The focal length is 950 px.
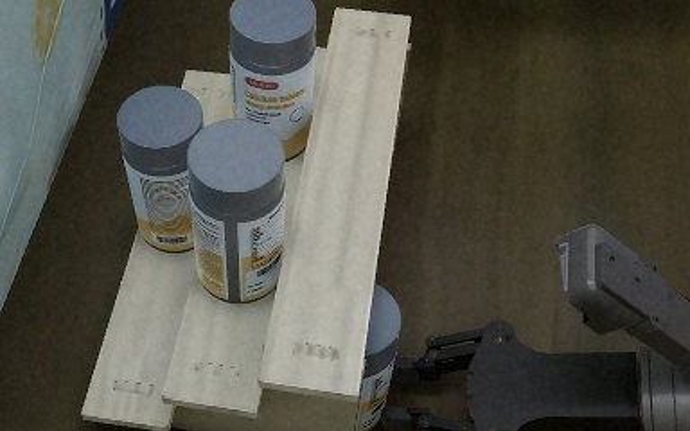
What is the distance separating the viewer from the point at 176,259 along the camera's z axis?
633 millimetres

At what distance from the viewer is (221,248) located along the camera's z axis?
52.3 cm

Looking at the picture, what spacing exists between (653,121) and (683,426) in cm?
33.5

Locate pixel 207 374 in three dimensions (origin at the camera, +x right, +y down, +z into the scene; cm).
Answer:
(-7.9, 9.1, 53.9)

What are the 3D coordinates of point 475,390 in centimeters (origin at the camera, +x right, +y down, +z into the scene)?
(7.8, 10.5, 57.7)

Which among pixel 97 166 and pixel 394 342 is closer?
pixel 394 342

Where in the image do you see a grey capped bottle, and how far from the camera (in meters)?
(220, 237), 0.515 meters

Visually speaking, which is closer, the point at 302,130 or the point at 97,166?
the point at 302,130

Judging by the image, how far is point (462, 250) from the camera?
0.71 m

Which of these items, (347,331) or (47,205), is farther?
(47,205)

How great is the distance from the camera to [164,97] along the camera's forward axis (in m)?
0.57

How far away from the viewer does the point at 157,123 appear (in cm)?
56.2

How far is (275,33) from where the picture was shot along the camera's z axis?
0.56 m

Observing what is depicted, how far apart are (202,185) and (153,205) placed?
11.6 centimetres

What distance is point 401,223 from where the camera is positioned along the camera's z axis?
719mm

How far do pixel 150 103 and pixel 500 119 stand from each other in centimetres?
32.7

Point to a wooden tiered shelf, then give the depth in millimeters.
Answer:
[202,358], 545 millimeters

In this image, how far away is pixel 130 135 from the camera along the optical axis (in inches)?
21.85

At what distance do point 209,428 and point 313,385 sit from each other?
13.1cm
